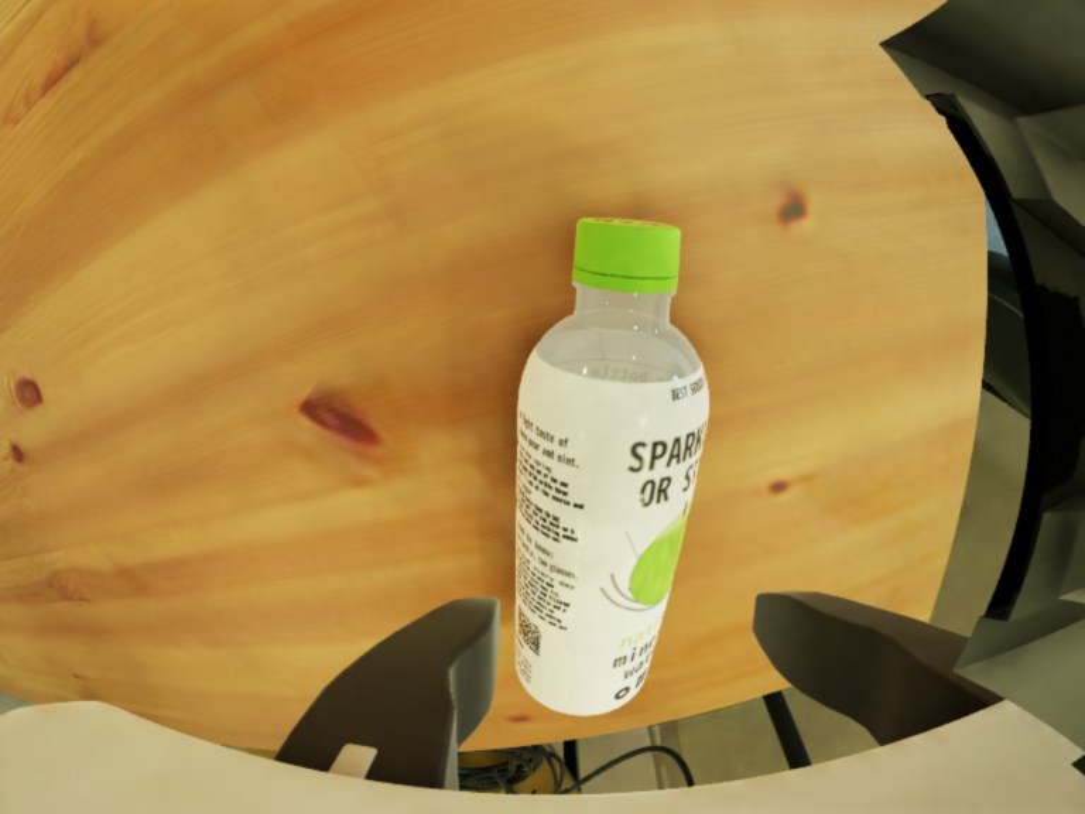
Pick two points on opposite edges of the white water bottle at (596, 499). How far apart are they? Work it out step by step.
True size ≈ 5.5 cm
Edge pixels: (517, 492), (689, 508)
Size in the image = sqrt((689 - 517)^2 + (508 - 492)^2) = 173 px
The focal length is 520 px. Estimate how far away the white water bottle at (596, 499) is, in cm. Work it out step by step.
Depth = focal length * true size / size in the image = 520 * 5.5 / 173 = 16.5 cm
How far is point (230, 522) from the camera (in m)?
0.223
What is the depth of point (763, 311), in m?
0.182
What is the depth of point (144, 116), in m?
0.142
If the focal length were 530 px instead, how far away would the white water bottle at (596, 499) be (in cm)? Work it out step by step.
Depth = focal length * true size / size in the image = 530 * 5.5 / 173 = 16.8 cm
